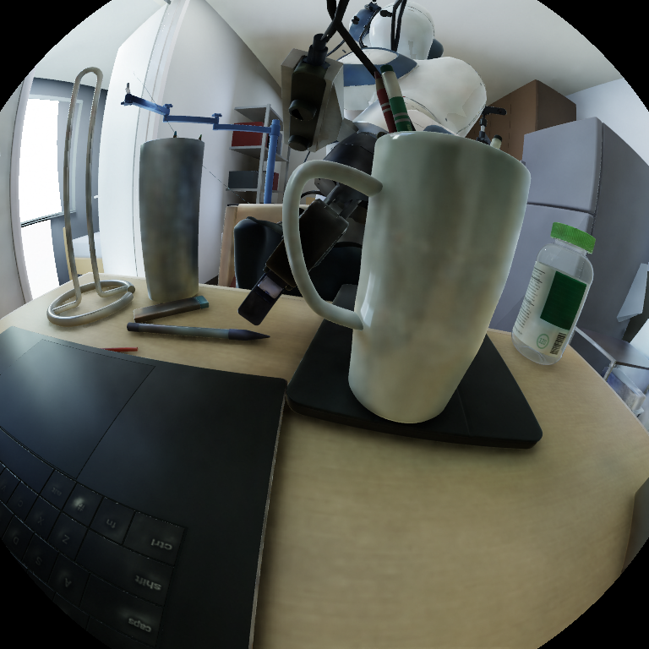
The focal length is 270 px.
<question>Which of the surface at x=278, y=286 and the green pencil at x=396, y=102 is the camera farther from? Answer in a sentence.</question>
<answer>Of the two, the surface at x=278, y=286 and the green pencil at x=396, y=102, the farther is the surface at x=278, y=286.</answer>
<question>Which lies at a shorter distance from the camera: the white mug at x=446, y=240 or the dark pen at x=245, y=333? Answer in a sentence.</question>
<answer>Between the white mug at x=446, y=240 and the dark pen at x=245, y=333, the one more in the foreground is the white mug.</answer>
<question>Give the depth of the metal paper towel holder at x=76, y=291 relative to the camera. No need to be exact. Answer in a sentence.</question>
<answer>The metal paper towel holder at x=76, y=291 sits 24 cm from the camera.</answer>
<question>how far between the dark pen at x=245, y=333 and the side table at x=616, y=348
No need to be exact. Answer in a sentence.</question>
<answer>Measured point to point, the dark pen at x=245, y=333 and the side table at x=616, y=348 are 157 cm apart.</answer>
